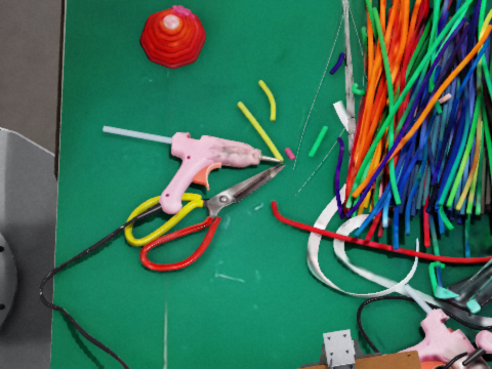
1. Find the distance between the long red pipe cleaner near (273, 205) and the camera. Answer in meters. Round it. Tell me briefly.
I'd say 2.2 m.
